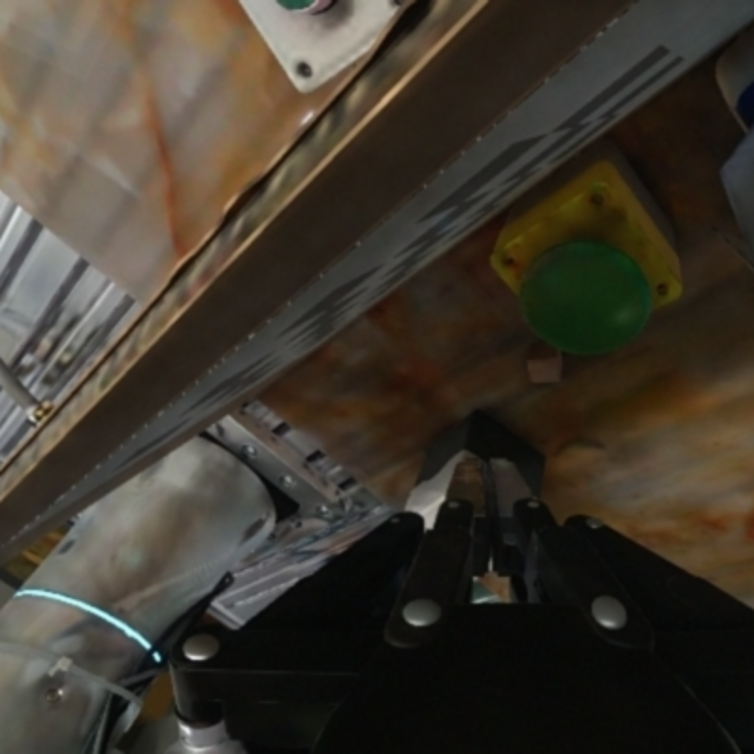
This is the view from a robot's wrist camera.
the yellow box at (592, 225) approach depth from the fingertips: 105 millimetres
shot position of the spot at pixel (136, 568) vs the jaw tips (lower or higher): lower
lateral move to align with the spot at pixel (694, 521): 184 millimetres right
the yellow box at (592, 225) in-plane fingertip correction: 55 millimetres right; 77 millimetres up
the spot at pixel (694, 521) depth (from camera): 478 millimetres
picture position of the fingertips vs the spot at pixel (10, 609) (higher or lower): higher
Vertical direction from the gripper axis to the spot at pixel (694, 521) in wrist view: down
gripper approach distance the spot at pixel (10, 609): 169 millimetres
